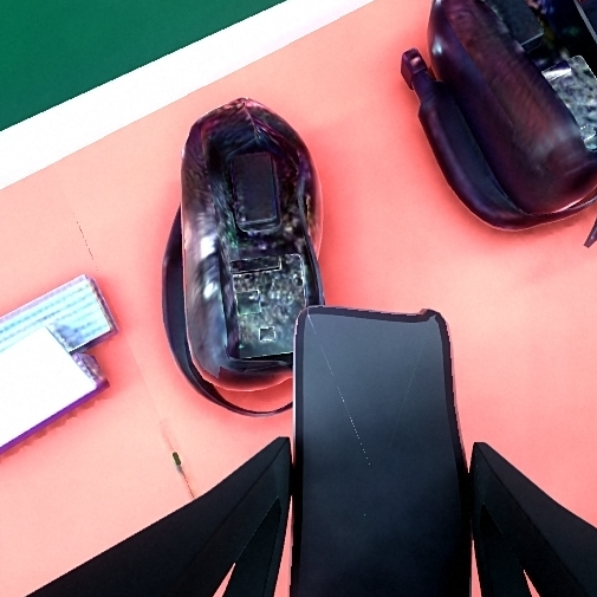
Question: find the forward offset of the black housing at pixel (x=557, y=101) from the fingertips along the approach axis
[A] 30 cm
[B] 51 cm
[C] 10 cm
[D] 18 cm
Answer: C

Question: Quick one: in the hand's frame, is the black housing at pixel (x=557, y=101) up or down from the tool line, and how far?
[A] down: 8 cm
[B] up: 8 cm
Answer: B

Question: What's the straight-line gap from fingertip to the white flat block at pixel (x=45, y=380)?
[A] 9 cm
[B] 5 cm
[C] 16 cm
Answer: C

Question: left/right distance from the fingertips to the black housing at pixel (x=557, y=101)
[A] left: 6 cm
[B] right: 6 cm
Answer: B

